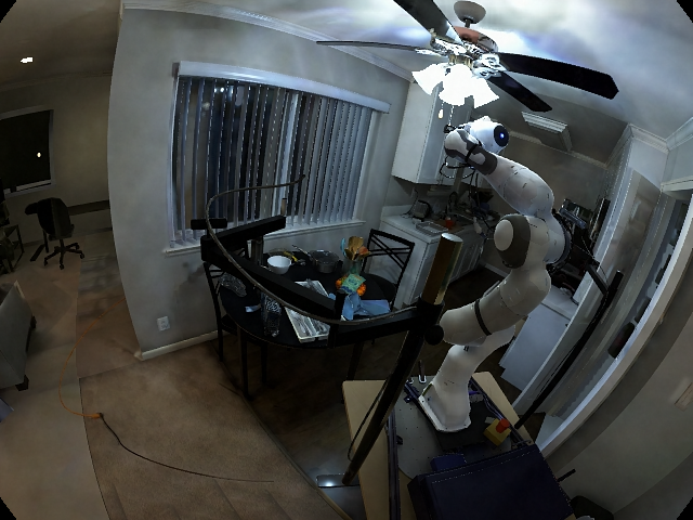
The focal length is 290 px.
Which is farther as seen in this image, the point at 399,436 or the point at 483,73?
the point at 483,73

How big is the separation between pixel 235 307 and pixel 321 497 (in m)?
1.190

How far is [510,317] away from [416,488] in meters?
0.512

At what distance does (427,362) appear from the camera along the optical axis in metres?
2.409

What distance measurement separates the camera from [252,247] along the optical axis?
6.040 ft

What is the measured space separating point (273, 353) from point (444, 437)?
1696 mm

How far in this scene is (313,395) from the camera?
190.2 cm

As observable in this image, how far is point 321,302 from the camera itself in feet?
1.168

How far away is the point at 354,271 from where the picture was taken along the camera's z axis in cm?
198.1

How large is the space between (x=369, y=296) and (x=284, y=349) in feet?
3.026

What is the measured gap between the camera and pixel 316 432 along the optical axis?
1628 millimetres

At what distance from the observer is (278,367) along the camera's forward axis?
2079mm

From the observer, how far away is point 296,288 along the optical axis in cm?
37.6

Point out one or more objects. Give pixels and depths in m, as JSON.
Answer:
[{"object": "ceiling fan blades", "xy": [558, 70], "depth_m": 0.644}, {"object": "white cutlery tray", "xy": [310, 326], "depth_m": 1.454}, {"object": "chair", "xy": [222, 323], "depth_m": 1.783}]

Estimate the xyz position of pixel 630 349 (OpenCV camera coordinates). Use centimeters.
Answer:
(89.2, 28.0, 56.2)

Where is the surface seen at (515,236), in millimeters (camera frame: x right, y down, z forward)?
(355, -49, 534)

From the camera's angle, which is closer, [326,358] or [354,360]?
[354,360]

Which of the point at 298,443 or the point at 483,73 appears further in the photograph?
the point at 298,443
